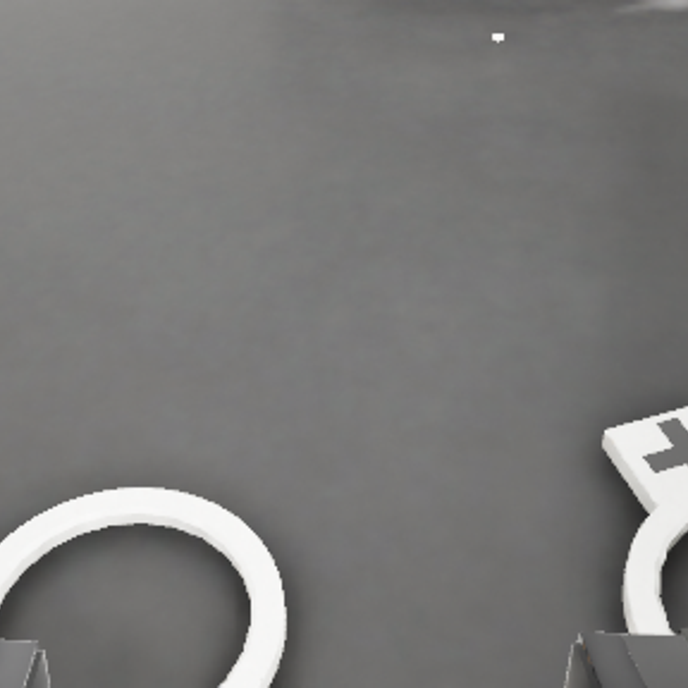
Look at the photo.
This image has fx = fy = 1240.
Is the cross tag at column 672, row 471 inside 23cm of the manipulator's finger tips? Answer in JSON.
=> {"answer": true}
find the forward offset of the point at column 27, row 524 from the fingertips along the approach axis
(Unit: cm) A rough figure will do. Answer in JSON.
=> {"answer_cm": 12}
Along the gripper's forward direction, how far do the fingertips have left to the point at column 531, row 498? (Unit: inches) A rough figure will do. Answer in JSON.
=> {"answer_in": 5}
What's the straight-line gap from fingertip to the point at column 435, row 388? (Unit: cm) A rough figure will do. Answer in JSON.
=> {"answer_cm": 16}
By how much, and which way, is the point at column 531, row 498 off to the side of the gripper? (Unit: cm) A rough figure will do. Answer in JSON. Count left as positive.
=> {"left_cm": -5}
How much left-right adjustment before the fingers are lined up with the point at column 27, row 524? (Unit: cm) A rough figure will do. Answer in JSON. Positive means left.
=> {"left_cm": 5}
